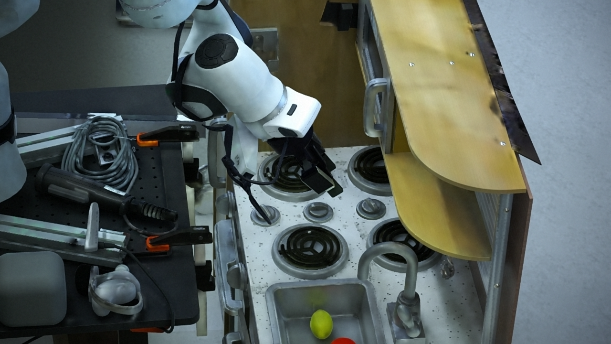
the grey cable at (x=72, y=158) depth estimate: 3.5 meters
distance camera to the black cylinder at (x=54, y=179): 3.4 meters
viewer distance to the oven knob at (x=232, y=280): 3.6 meters
the spot at (x=544, y=160) depth: 4.7 meters
lens-to-spot at (x=521, y=214) distance: 3.2 meters
closer one (the tap spout at (x=410, y=294), the spot at (x=217, y=320)): the tap spout at (x=410, y=294)
